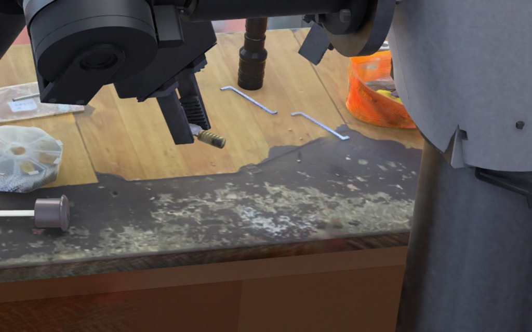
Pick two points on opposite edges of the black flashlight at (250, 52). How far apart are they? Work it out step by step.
True size: about 3.3 cm
Edge pixels: (239, 52), (267, 54)
Apparent size = sqrt((267 - 239)^2 + (54 - 52)^2) = 28 px
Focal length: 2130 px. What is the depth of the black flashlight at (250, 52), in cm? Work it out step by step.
Distance from the camera = focal length * true size / apparent size = 2130 * 3.3 / 28 = 251.0 cm
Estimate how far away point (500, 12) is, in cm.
166.2
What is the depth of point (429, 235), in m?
1.878
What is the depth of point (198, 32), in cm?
222.6
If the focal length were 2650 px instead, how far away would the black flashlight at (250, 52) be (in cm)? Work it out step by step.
Distance from the camera = focal length * true size / apparent size = 2650 * 3.3 / 28 = 312.3 cm
